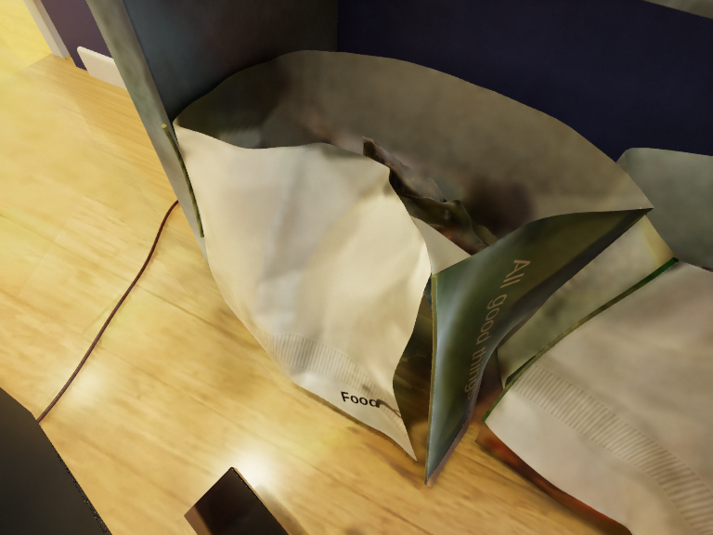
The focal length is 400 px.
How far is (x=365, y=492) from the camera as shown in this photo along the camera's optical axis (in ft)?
2.19

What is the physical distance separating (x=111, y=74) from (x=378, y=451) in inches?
50.42

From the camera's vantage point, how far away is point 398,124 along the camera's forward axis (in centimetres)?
70.6

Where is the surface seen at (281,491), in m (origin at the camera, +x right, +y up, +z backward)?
(-0.124, -0.372, -0.659)

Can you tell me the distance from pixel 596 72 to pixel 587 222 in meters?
0.36

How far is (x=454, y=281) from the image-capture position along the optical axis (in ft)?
1.30

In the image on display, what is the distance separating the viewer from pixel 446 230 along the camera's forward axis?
56.5 cm

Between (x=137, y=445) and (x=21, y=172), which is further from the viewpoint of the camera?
(x=21, y=172)

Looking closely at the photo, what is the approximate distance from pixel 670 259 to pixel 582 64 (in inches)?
16.09

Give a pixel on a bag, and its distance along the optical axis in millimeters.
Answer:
(358, 189), 509 millimeters

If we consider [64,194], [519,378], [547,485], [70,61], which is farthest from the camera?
[70,61]

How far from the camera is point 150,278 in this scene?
86.2 cm

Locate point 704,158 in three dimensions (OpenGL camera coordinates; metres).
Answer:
(0.454, 0.143, -0.519)

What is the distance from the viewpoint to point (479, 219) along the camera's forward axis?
0.75 metres

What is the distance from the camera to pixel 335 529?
63.5 centimetres

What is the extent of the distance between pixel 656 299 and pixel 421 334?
449mm

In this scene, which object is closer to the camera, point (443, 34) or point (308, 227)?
point (308, 227)

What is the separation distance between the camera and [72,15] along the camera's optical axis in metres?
1.09
